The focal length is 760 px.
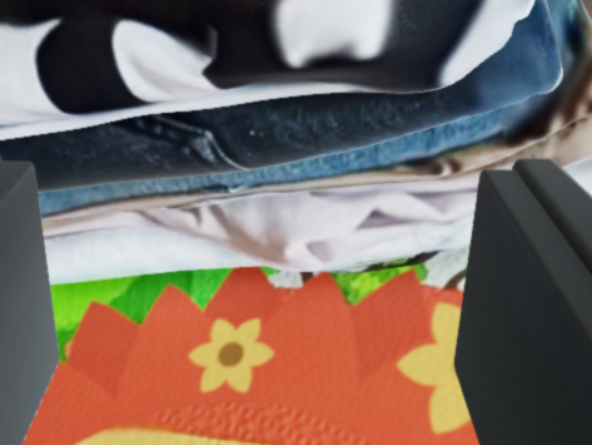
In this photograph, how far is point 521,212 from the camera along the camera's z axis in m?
0.061

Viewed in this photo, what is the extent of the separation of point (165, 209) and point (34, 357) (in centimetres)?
22.9

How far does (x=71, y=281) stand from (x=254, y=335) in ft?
0.294

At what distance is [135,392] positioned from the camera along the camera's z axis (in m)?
0.298

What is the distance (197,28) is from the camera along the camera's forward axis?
193 millimetres

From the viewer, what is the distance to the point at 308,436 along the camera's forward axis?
0.879 ft

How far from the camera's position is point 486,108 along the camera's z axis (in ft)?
0.756

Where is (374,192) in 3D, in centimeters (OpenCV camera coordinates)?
(2.8, -1.1, 26.9)

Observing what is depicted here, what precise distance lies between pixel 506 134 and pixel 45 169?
15.6 cm

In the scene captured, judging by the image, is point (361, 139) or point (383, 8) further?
point (361, 139)

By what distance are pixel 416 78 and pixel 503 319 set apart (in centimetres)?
13.9

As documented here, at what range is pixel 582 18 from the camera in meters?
0.239

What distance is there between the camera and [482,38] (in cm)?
19.0

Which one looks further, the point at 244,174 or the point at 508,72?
the point at 244,174

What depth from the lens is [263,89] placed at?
209 millimetres

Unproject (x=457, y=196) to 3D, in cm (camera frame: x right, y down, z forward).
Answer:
(5.6, -0.9, 26.6)

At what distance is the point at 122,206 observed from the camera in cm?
29.8

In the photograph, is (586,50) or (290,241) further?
(290,241)

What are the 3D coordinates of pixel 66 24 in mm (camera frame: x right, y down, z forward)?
(-63, -54, 208)

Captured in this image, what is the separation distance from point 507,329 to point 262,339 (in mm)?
241

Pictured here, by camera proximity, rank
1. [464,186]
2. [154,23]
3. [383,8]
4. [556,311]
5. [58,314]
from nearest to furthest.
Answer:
1. [556,311]
2. [383,8]
3. [154,23]
4. [464,186]
5. [58,314]

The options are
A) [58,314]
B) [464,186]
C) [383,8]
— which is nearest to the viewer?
[383,8]

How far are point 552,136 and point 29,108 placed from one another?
165mm
